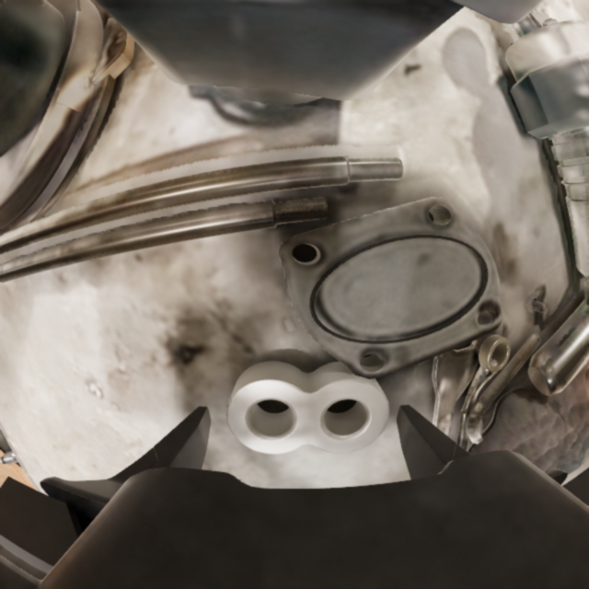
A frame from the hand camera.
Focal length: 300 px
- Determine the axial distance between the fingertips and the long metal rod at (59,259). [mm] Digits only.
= 23
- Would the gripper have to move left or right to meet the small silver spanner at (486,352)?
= right
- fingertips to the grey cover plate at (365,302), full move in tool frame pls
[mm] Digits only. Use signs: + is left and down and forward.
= (-25, -50, 14)
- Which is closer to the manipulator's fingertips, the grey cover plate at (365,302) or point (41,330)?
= grey cover plate at (365,302)
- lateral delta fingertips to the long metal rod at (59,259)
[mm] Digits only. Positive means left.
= 127
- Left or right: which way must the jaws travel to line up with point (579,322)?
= right
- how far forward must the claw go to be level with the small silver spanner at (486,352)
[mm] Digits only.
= 12
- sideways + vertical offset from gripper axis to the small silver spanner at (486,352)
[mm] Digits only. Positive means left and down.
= (-93, -23)
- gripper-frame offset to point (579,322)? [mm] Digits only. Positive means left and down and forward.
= (-167, -37, 11)
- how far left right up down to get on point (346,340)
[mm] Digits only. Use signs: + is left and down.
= (-17, -35)
